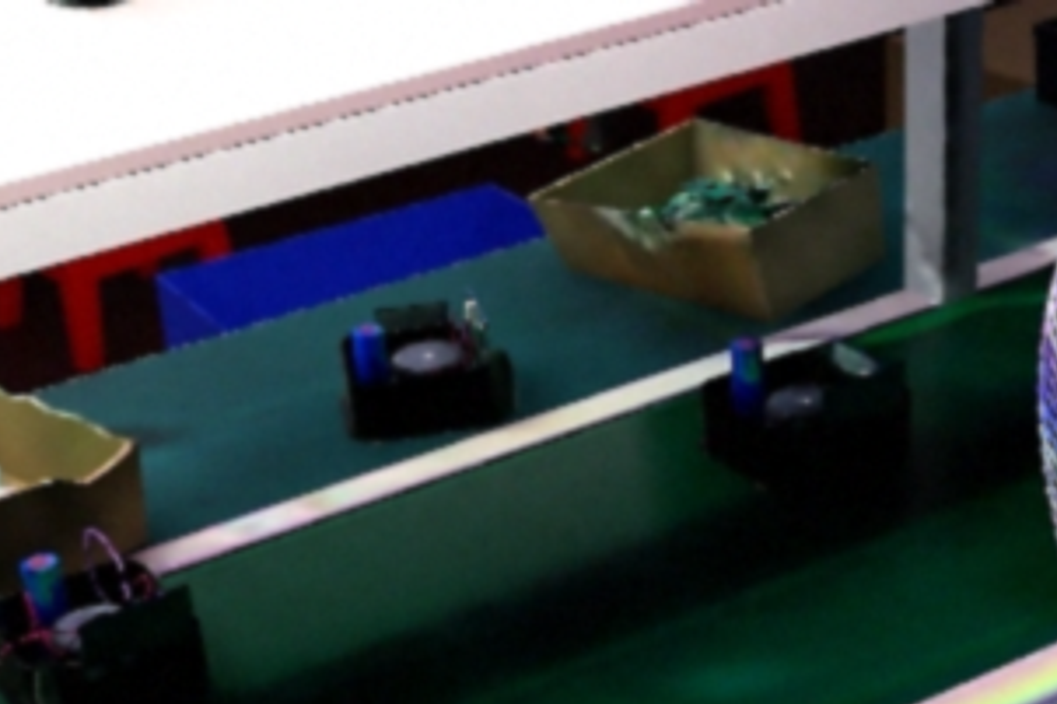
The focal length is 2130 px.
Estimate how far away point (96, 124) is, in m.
0.826
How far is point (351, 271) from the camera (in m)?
3.410
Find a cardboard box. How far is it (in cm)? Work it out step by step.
Position in the image: (701, 267)
Opposite edges: (564, 179), (885, 256)
Size in pixels = sqrt((885 - 564)^2 + (256 - 179)^2) = 330 px
True size ≈ 27.4 cm
Depth = focal length * true size / size in pixels = 2130 * 27.4 / 330 = 176.9 cm
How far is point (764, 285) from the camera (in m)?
1.661
